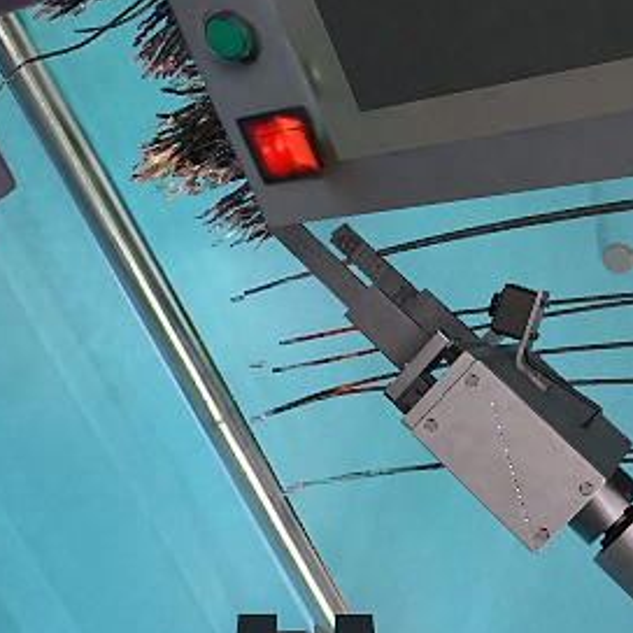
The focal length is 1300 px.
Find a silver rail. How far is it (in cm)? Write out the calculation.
Location: (299, 559)
Opposite edges: (161, 360), (202, 337)
Size in the image = sqrt((202 - 161)^2 + (360 - 337)^2) = 47 px
Physical size ≈ 4.5 cm
Distance from the camera = focal length * physical size / size in the image = 1300 * 4.5 / 47 = 124.5 cm
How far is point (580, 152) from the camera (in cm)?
39.3
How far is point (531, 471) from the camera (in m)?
0.524
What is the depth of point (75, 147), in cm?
114.7
